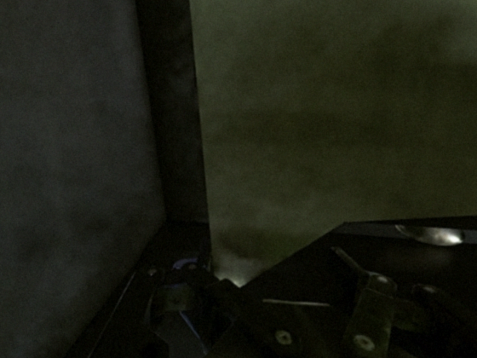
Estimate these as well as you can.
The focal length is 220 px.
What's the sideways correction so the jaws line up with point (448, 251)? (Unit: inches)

Right by 7.0 inches

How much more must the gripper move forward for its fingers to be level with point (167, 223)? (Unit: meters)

0.081 meters

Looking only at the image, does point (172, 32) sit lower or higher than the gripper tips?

Higher

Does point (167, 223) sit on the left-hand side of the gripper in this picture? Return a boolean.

True

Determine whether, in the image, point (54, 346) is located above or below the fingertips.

Below

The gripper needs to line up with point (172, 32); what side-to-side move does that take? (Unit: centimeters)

Left by 7.7 centimeters

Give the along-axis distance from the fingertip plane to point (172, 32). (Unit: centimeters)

4.7 centimeters

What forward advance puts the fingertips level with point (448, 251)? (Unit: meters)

0.034 meters

